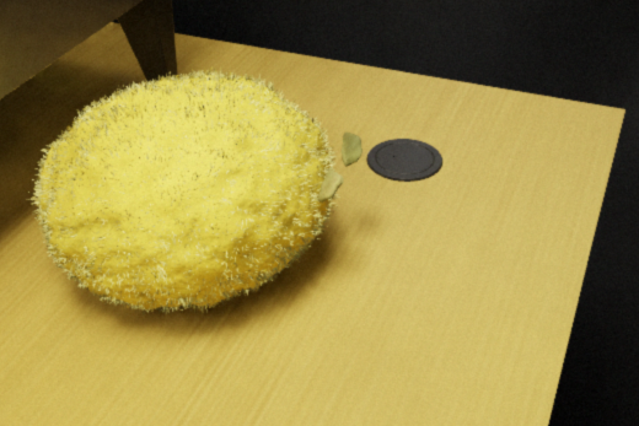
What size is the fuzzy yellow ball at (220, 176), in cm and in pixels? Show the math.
True size ≈ 16.6 cm
Edge pixels: (43, 241), (326, 138)
Size in pixels = √((326 - 43)² + (241 - 138)²) = 301 px
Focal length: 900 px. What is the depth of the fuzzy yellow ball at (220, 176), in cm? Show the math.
Distance = focal length × true size / size in pixels = 900 × 16.6 / 301 = 49.6 cm
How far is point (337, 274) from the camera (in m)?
0.524
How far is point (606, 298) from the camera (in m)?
0.912
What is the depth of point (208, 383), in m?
0.457
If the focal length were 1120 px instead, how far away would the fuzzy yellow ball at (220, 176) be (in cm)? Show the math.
Distance = focal length × true size / size in pixels = 1120 × 16.6 / 301 = 61.8 cm
